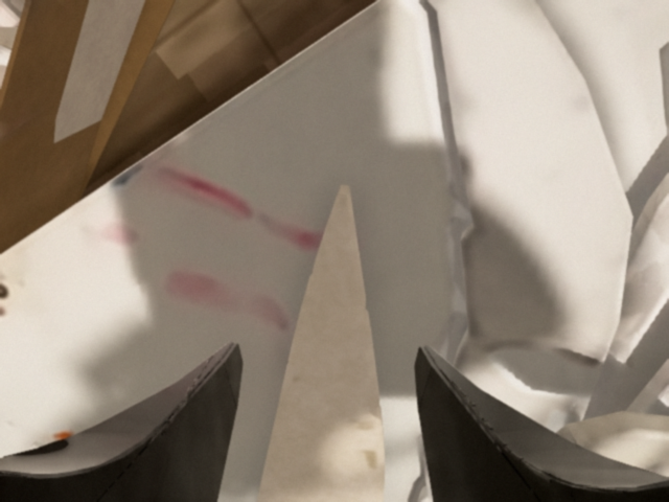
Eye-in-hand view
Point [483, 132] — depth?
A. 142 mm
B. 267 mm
A
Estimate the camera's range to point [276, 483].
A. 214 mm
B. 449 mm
A
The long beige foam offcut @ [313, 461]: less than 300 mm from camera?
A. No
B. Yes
B
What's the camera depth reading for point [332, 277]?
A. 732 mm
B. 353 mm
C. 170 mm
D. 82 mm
C
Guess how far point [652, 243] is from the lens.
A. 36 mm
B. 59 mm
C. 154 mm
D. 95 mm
C
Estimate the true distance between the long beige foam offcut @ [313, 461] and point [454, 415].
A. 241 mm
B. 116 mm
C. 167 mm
B
